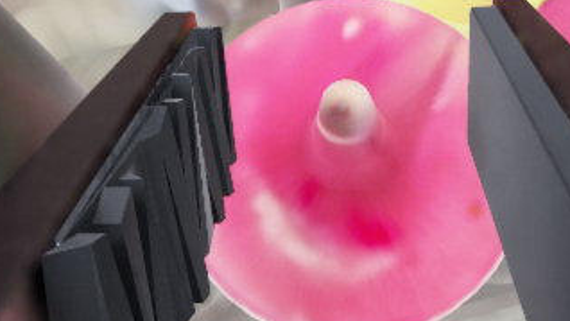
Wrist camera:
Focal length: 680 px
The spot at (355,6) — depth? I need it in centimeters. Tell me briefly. Maybe 11.8 cm.
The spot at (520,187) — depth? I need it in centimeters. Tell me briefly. Maybe 5.9 cm.
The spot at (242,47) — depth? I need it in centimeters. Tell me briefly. Maybe 11.9 cm.
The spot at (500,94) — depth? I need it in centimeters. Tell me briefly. Maybe 6.5 cm.
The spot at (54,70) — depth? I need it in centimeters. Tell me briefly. Maybe 10.5 cm.
